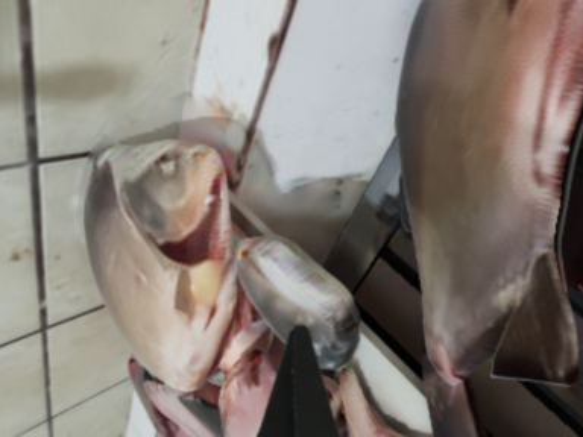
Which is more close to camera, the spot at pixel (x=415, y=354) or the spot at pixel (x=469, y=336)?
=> the spot at pixel (x=469, y=336)
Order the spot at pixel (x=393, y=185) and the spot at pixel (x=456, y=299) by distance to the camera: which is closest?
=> the spot at pixel (x=456, y=299)
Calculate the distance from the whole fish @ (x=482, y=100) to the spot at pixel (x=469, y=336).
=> 5.6 inches
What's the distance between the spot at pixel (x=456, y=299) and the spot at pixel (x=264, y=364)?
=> 6.4 inches
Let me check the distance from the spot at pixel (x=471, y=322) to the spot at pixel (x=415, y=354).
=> 8.9 inches
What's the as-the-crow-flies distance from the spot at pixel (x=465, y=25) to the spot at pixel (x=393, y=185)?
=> 6.9 inches
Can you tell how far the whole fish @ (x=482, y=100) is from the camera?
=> 10.0 inches
